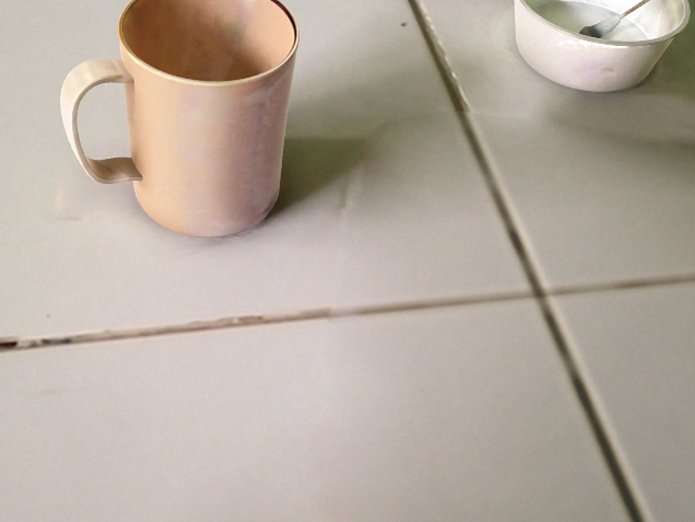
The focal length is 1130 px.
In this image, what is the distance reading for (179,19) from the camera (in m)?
0.554

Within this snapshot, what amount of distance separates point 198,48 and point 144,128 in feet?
0.228

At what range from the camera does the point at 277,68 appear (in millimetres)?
501

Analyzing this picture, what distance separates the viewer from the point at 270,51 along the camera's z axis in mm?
557

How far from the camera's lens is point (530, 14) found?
65.4 cm

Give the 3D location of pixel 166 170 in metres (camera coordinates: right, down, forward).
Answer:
(-0.085, -0.043, 0.533)

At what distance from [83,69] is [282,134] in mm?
101

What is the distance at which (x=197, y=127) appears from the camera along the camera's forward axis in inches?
20.00

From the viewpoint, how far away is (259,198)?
56.0 cm

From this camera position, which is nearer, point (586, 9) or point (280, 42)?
point (280, 42)

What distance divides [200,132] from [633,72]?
0.960ft

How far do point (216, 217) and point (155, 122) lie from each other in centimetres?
6.2

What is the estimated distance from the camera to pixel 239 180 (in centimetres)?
53.9

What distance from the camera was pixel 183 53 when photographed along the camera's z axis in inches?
22.42

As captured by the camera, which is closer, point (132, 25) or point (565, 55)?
point (132, 25)

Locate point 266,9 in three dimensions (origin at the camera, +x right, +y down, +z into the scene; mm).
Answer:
(-39, -122, 544)

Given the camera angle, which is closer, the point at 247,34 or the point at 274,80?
the point at 274,80
